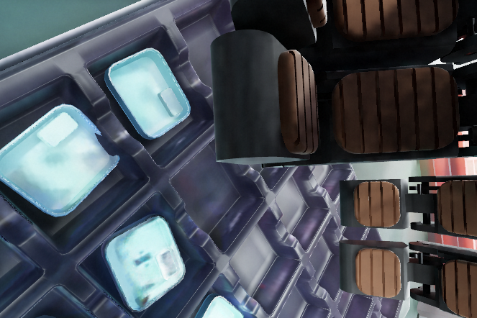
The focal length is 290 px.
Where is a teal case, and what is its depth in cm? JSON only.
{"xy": [53, 166], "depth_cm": 13.6}
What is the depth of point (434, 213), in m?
0.106
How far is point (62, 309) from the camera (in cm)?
13.7
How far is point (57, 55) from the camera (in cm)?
12.2
